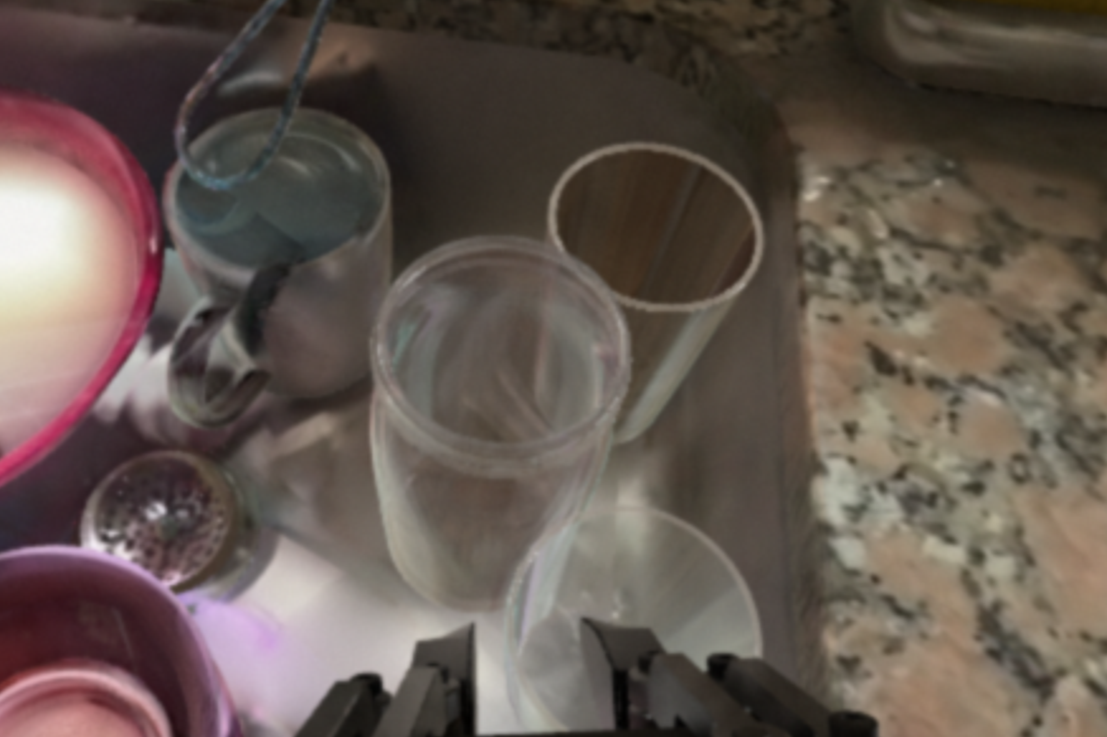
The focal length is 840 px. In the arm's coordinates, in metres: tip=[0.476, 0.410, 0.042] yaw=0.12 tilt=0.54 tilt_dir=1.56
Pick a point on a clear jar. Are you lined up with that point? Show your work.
Clear jar: at (523, 398)
Spot straight below the gripper: (512, 666)
Gap right in the image ≈ 0.008 m
Gap up in the image ≈ 0.088 m
Image right, in the arm's axes = (cos(yaw), sin(yaw)) = (cos(0.12), sin(0.12)) = (0.993, 0.120)
Image up, in the arm's axes = (-sin(yaw), cos(yaw)) = (-0.120, 0.993)
Move = gap right · image right + gap up · image up = 0.008 · (0.993, 0.120) + 0.088 · (-0.120, 0.993) = (-0.003, 0.088) m
Target = tip + move = (0.476, 0.410) + (-0.003, 0.088) = (0.473, 0.498) m
Distance to move = √((-0.003)² + 0.088²) = 0.088 m
Lined up (within 0.02 m)? 0.088 ≥ 0.02, so no
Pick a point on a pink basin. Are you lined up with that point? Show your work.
Pink basin: at (8, 246)
Spot straight below the gripper: (512, 666)
Gap right in the image ≈ -0.181 m
Gap up in the image ≈ 0.153 m
Image right, in the arm's axes = (cos(yaw), sin(yaw)) = (cos(0.12), sin(0.12)) = (0.993, 0.120)
Image up, in the arm's axes = (-sin(yaw), cos(yaw)) = (-0.120, 0.993)
Move = gap right · image right + gap up · image up = -0.181 · (0.993, 0.120) + 0.153 · (-0.120, 0.993) = (-0.198, 0.130) m
Target = tip + move = (0.476, 0.410) + (-0.198, 0.130) = (0.278, 0.540) m
Distance to move = √((-0.198)² + 0.130²) = 0.237 m
Lined up (within 0.02 m)? 0.237 ≥ 0.02, so no
